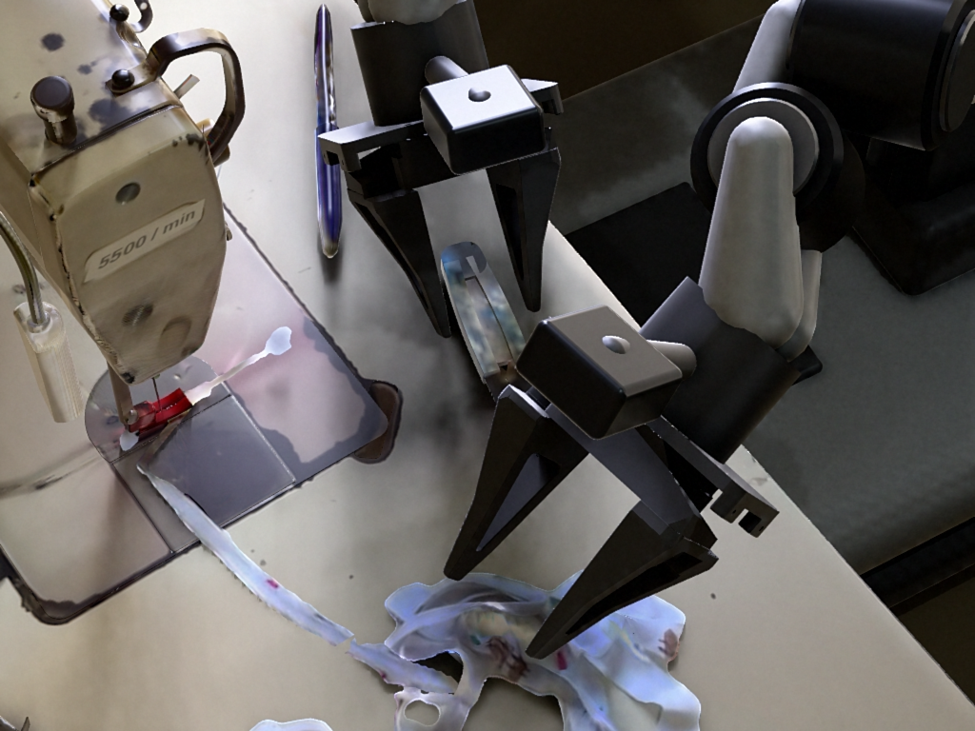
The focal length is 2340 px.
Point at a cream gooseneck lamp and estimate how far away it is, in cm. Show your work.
Location: (29, 319)
Opposite edges: (16, 322), (56, 308)
Apparent size = √((56 − 16)² + (322 − 308)²) = 42 px
Real size ≈ 1.6 cm
Depth = focal length × real size ÷ apparent size = 2340 × 1.6 ÷ 42 = 89.1 cm
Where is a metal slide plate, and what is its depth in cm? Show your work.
Location: (241, 476)
Opposite edges: (182, 492), (262, 434)
Apparent size = √((262 − 182)² + (492 − 434)²) = 99 px
Real size ≈ 4.5 cm
Depth = focal length × real size ÷ apparent size = 2340 × 4.5 ÷ 99 = 106.4 cm
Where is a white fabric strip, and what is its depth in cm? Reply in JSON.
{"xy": [189, 515], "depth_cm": 103.0}
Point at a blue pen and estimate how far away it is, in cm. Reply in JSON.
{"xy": [328, 206], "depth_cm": 110.6}
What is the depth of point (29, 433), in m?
1.05
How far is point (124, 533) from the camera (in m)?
1.03
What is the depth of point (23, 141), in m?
0.87
